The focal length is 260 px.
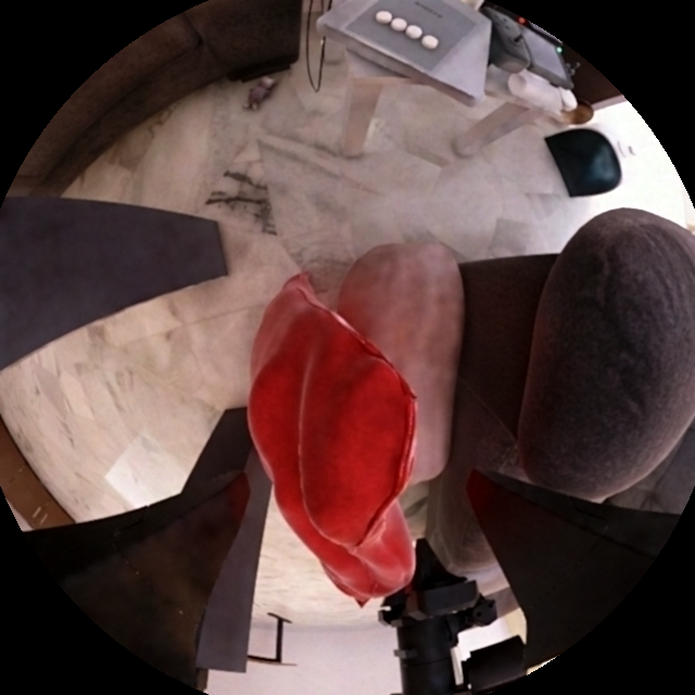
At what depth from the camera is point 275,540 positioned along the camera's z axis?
3.217 feet

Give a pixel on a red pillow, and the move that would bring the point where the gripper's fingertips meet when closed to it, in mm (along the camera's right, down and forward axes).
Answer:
(355, 405), offset (-2, -30, -11)

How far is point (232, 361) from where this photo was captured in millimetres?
639

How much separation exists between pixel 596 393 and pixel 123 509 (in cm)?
201.7

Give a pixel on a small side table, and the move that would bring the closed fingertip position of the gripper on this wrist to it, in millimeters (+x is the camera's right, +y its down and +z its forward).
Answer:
[356,101], offset (9, -392, 171)

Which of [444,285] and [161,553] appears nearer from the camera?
[161,553]

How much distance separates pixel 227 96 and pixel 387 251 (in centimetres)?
61.9

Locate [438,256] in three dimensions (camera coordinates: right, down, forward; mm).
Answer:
(116, -116, 301)

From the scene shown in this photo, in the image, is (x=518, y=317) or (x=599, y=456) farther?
(x=518, y=317)

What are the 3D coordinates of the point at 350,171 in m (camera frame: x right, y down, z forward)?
(0.006, -0.403, 0.493)

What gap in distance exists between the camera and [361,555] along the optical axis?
0.367 feet

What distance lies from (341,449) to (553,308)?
0.152m

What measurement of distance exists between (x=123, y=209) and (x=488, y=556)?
0.871 m

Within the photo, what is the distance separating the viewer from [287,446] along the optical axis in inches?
4.60

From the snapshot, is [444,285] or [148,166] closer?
[444,285]

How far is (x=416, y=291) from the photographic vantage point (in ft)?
0.954

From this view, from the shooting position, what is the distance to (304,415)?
85mm

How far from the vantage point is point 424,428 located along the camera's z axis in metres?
0.368

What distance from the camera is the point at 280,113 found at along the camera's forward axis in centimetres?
42.2
